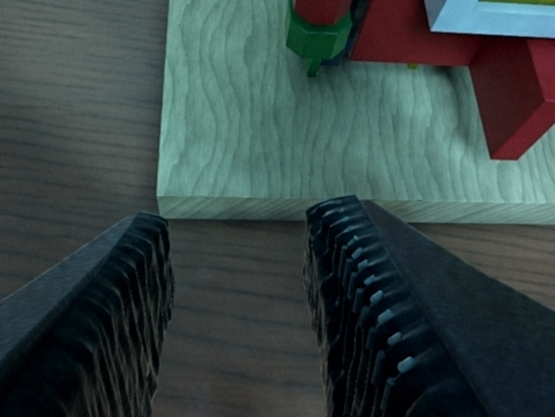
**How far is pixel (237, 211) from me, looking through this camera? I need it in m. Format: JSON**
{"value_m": 0.172}

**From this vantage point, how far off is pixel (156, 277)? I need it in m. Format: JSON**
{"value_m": 0.080}

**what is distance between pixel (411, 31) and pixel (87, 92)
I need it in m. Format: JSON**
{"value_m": 0.111}

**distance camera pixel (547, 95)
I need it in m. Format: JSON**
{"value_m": 0.129}

